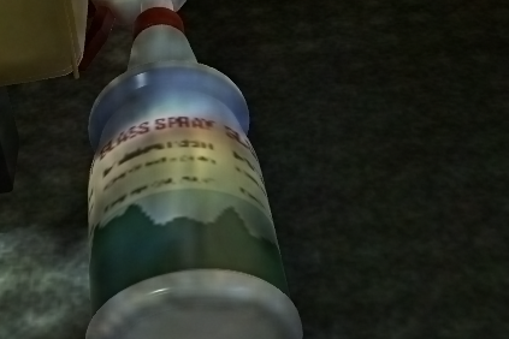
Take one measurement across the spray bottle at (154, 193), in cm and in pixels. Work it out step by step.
Physical size ≈ 8.0 cm
Edge pixels: (88, 210), (259, 167)
Size in the image = √((259 - 88)² + (210 - 167)²) = 176 px
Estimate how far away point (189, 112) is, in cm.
36.6
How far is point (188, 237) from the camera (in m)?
0.30
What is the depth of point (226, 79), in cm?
39.9
